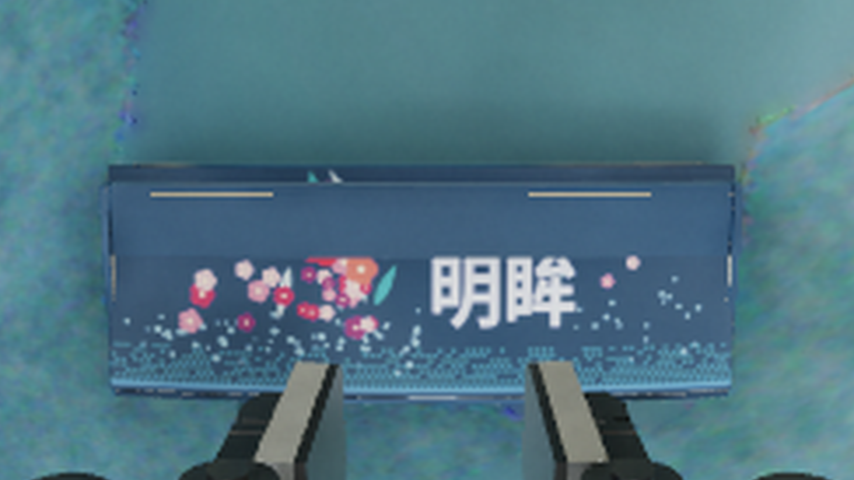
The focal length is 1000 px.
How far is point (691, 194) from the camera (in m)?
0.229
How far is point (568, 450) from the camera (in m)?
0.118
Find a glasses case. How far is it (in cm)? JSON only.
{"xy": [348, 236], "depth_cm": 23.3}
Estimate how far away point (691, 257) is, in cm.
23.3
